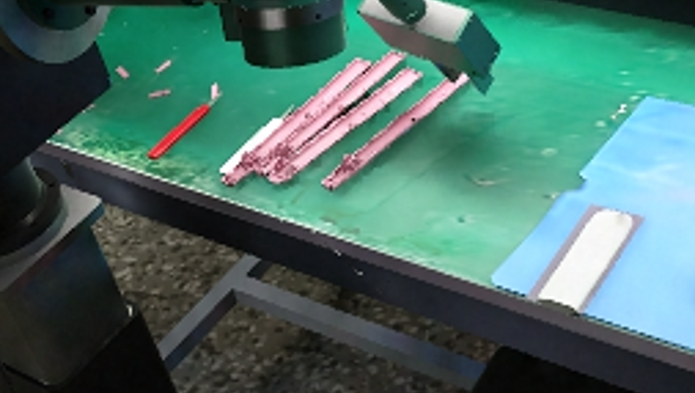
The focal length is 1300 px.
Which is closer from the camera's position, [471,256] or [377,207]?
[471,256]

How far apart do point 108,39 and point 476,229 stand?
30.77 inches

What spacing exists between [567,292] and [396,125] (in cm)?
40.5

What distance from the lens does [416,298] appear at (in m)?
1.536

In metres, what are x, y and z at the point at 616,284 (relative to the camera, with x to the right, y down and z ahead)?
(0.288, 0.094, 1.382)

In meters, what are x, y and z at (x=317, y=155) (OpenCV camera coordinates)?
(-0.038, -0.052, 1.659)

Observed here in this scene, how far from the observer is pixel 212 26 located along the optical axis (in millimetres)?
1982

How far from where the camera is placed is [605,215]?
144.7 centimetres

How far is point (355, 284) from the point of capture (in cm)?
159.7

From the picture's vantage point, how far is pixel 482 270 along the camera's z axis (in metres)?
1.448

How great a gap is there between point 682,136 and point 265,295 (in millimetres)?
1203

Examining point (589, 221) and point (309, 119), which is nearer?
point (589, 221)

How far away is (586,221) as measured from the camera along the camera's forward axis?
1.458 meters

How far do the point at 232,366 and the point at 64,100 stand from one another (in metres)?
1.639

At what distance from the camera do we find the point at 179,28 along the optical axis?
6.551ft

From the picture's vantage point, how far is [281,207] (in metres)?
1.610

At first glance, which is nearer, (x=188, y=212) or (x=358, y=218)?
(x=358, y=218)
